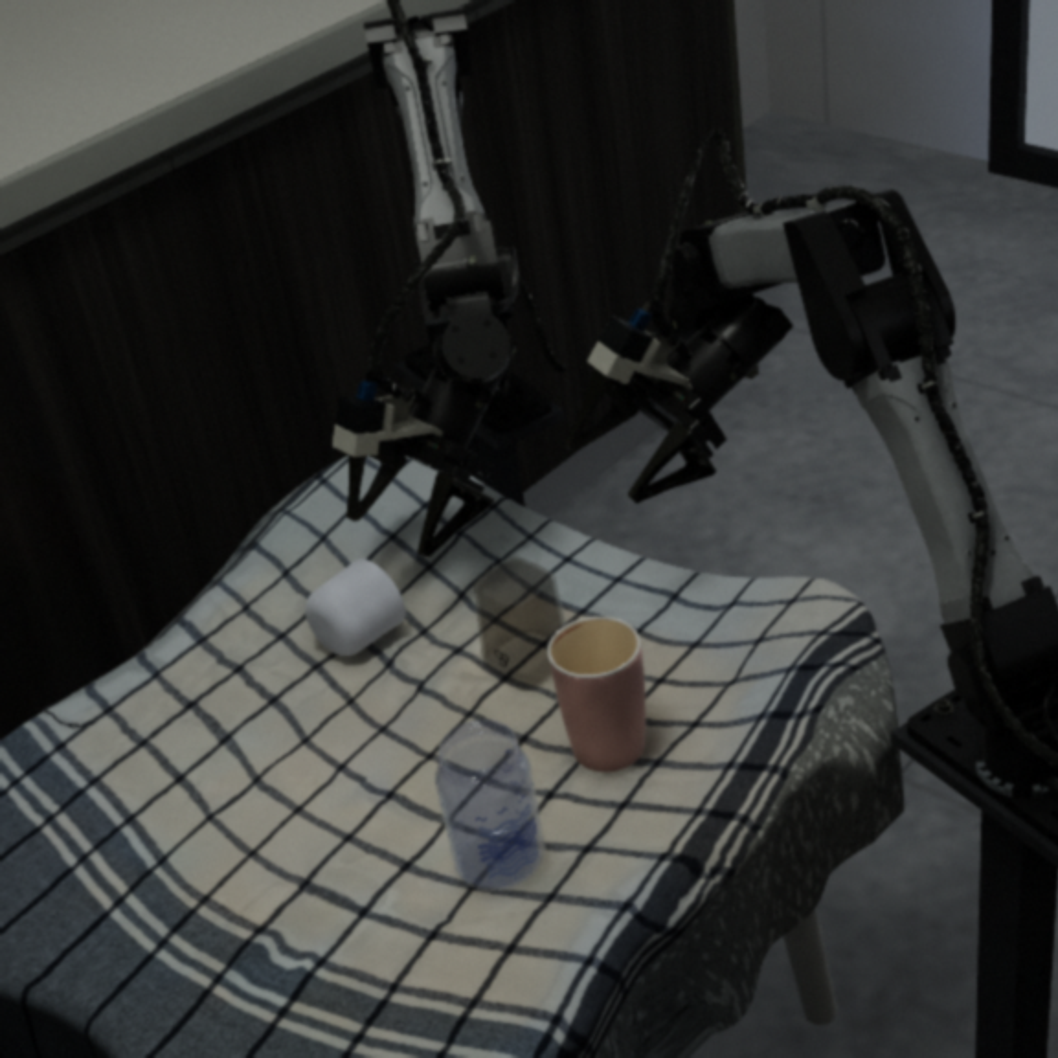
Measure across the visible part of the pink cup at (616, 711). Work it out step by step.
True size ≈ 6.6 cm
Edges: (564, 722), (646, 706)
Size in pixels = √((646 - 564)² + (722 - 706)²) = 84 px
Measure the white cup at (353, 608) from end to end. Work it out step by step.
True size ≈ 8.3 cm
Edges: (315, 635), (392, 581)
Size in pixels = √((392 - 315)² + (635 - 581)²) = 94 px
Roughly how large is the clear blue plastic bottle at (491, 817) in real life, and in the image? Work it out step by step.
True size ≈ 13.0 cm
Edges: (472, 720), (505, 888)
Size in pixels = √((505 - 472)² + (888 - 720)²) = 171 px
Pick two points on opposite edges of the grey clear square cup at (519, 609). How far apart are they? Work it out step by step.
True size ≈ 11.5 cm
Edges: (513, 556), (529, 690)
Size in pixels = √((529 - 513)² + (690 - 556)²) = 135 px
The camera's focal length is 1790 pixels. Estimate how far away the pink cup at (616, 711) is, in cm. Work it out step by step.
Depth = focal length × true size / size in pixels = 1790 × 6.6 / 84 = 140.6 cm
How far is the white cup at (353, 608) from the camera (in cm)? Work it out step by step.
Depth = focal length × true size / size in pixels = 1790 × 8.3 / 94 = 158.1 cm
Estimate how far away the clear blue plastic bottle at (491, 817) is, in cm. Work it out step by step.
Depth = focal length × true size / size in pixels = 1790 × 13.0 / 171 = 136.1 cm
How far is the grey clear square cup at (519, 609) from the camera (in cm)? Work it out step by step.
Depth = focal length × true size / size in pixels = 1790 × 11.5 / 135 = 152.5 cm
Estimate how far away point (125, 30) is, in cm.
192.8
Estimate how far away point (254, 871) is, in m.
1.39
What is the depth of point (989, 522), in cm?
132.4
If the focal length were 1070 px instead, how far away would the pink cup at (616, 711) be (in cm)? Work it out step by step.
Depth = focal length × true size / size in pixels = 1070 × 6.6 / 84 = 84.1 cm
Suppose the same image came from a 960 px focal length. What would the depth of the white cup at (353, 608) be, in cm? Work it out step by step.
Depth = focal length × true size / size in pixels = 960 × 8.3 / 94 = 84.8 cm
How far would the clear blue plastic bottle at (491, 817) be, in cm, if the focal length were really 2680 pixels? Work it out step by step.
Depth = focal length × true size / size in pixels = 2680 × 13.0 / 171 = 203.7 cm
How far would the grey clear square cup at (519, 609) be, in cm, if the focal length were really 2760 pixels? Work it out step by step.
Depth = focal length × true size / size in pixels = 2760 × 11.5 / 135 = 235.1 cm
